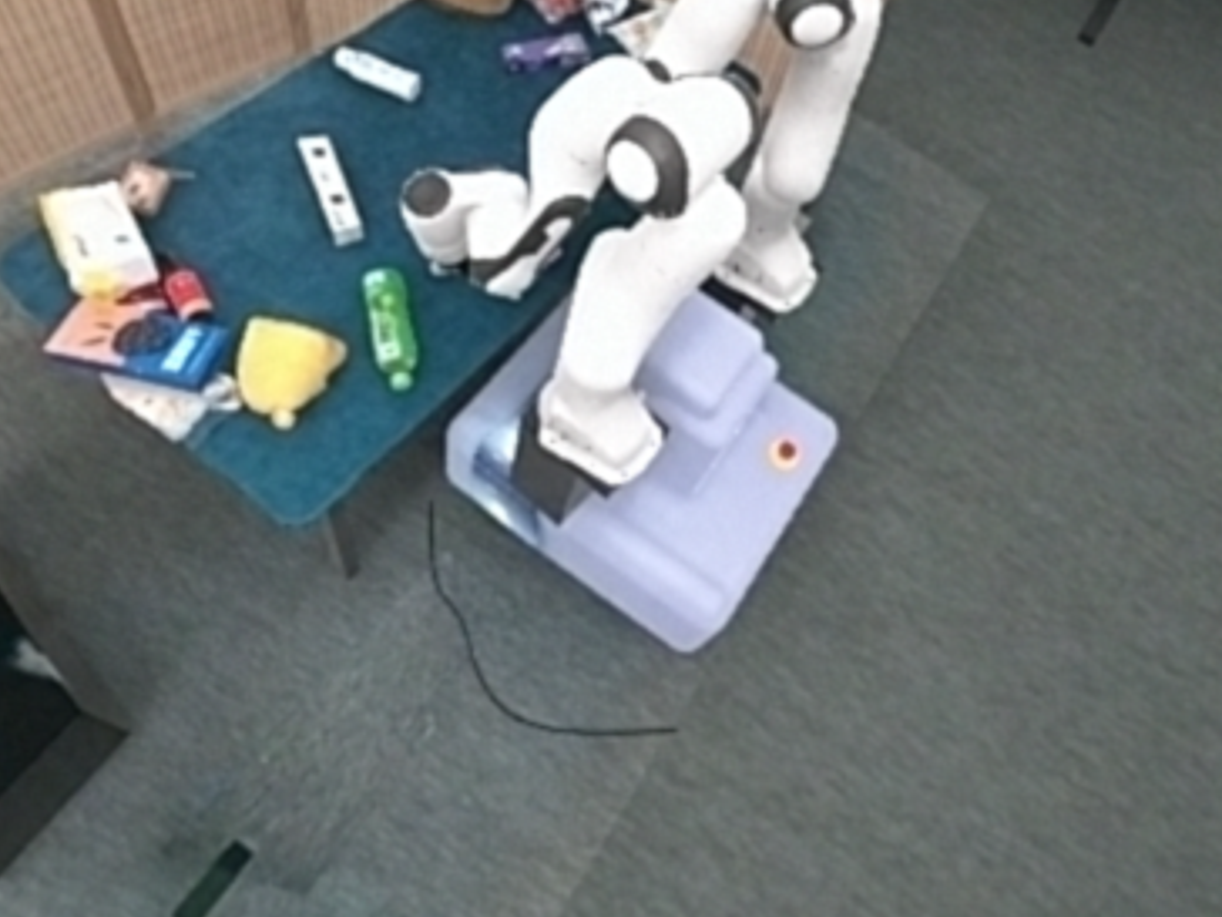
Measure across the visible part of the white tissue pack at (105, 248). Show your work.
Physical size ≈ 19.2 cm
Edge pixels: (89, 188), (119, 298)
Size in pixels = √((119 - 89)² + (298 - 188)²) = 114 px
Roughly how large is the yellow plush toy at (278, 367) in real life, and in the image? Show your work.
Physical size ≈ 15.9 cm
Edge pixels: (252, 408), (307, 325)
Size in pixels = √((307 - 252)² + (408 - 325)²) = 100 px
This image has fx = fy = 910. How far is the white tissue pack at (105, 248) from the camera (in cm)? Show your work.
Depth = focal length × physical size / size in pixels = 910 × 19.2 / 114 = 153.3 cm
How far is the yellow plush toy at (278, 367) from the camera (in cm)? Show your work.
Depth = focal length × physical size / size in pixels = 910 × 15.9 / 100 = 144.7 cm
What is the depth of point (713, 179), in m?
1.054
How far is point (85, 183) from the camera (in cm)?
244.9
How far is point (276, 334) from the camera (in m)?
1.478
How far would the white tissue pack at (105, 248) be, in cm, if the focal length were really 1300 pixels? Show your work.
Depth = focal length × physical size / size in pixels = 1300 × 19.2 / 114 = 218.9 cm
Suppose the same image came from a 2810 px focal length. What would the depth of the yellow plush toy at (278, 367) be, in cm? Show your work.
Depth = focal length × physical size / size in pixels = 2810 × 15.9 / 100 = 446.8 cm
